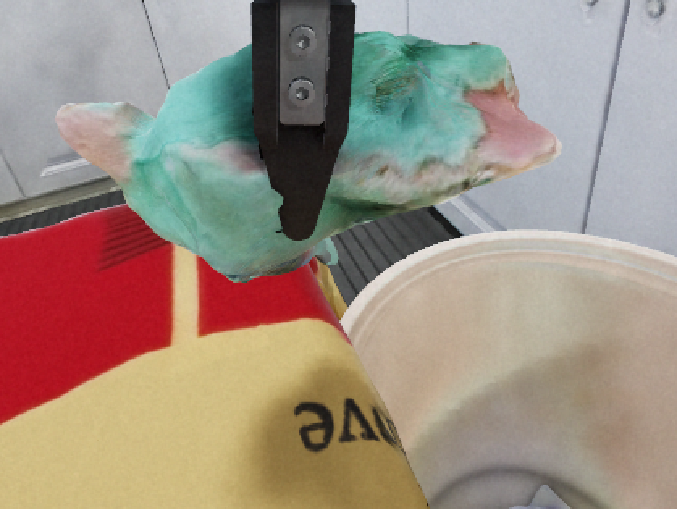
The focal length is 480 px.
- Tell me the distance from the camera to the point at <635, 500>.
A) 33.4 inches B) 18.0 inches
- B
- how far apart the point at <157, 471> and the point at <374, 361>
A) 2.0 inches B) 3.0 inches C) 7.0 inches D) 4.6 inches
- C
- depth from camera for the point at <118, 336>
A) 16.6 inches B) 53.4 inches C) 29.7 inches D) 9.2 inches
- D
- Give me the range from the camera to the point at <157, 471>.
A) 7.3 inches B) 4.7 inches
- A
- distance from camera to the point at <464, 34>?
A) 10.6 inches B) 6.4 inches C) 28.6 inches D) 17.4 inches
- C
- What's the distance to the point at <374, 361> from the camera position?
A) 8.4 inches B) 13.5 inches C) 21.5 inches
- B
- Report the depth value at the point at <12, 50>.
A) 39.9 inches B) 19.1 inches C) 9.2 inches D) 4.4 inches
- A
